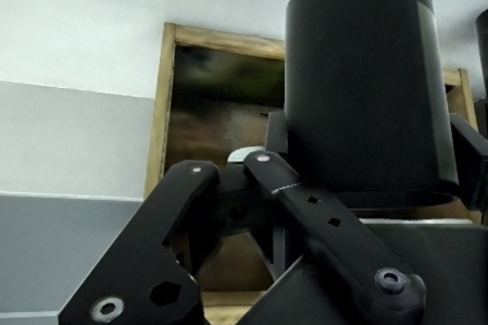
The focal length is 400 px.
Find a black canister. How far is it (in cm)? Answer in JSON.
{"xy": [341, 123], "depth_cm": 12.9}
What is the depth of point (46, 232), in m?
0.367
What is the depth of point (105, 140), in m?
0.389
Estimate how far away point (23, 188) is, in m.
0.355
